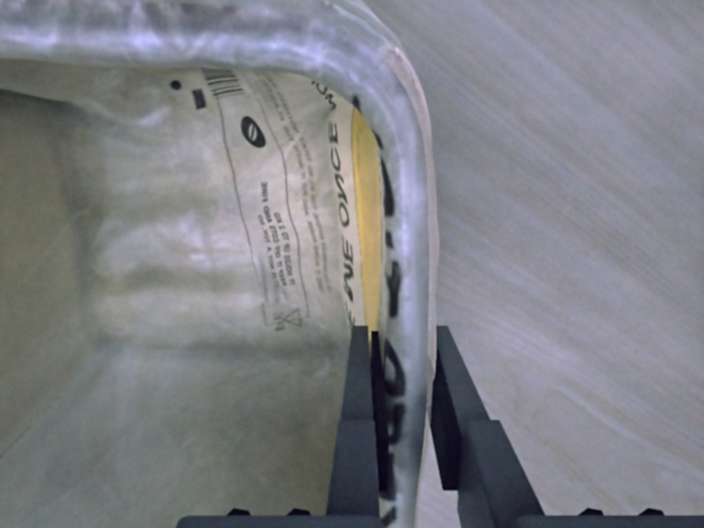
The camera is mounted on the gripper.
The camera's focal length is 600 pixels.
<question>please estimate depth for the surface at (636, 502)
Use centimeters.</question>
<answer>About 34.7 cm</answer>
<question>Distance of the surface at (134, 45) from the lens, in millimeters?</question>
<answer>About 104 mm</answer>
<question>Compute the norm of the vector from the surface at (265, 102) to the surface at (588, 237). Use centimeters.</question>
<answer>About 16.8 cm</answer>
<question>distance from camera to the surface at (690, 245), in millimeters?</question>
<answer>About 290 mm</answer>
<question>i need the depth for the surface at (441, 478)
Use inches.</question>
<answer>About 4.6 in</answer>
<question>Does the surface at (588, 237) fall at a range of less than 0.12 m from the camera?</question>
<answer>No</answer>
